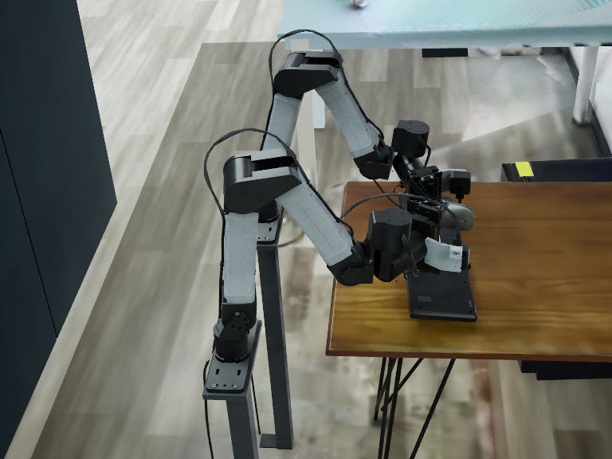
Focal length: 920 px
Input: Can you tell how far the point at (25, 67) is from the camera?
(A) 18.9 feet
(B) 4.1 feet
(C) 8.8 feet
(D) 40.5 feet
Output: (C)
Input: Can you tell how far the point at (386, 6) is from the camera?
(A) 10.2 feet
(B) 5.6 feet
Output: (A)
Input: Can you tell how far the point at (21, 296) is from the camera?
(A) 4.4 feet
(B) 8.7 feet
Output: (B)
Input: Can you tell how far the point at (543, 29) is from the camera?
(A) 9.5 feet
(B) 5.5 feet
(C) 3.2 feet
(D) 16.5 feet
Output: (A)
